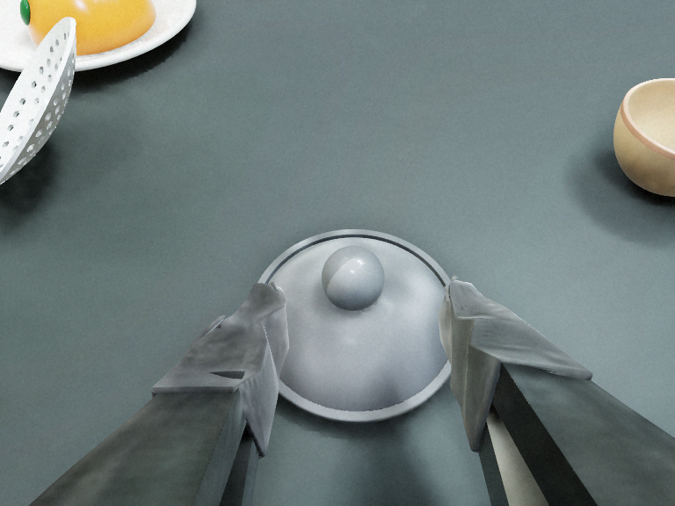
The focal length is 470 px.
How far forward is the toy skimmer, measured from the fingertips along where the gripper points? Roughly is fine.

About 5 cm.

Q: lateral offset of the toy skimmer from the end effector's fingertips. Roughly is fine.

Left 9 cm.

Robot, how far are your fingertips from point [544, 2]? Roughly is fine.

About 22 cm.

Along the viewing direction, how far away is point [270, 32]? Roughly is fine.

About 22 cm.

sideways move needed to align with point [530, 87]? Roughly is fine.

Right 7 cm.

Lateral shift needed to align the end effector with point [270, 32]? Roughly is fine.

Left 4 cm.

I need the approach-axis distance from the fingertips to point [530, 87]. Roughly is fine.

About 12 cm.

